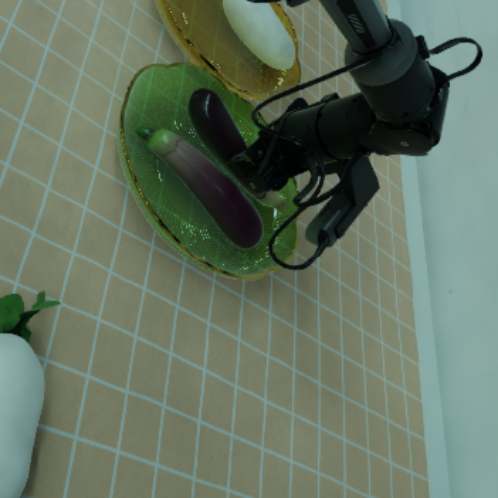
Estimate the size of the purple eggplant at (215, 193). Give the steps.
True size: about 15.2 cm
Edge pixels: (160, 129), (258, 242)
Size in pixels = sqrt((258 - 160)^2 + (242 - 129)^2) = 150 px
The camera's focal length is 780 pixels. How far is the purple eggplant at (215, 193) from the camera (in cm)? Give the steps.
Depth = focal length * true size / size in pixels = 780 * 15.2 / 150 = 79.0 cm
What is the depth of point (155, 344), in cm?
68.9
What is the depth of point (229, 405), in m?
0.725
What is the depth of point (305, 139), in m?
0.736
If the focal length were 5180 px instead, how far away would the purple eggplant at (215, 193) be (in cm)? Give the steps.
Depth = focal length * true size / size in pixels = 5180 * 15.2 / 150 = 524.9 cm
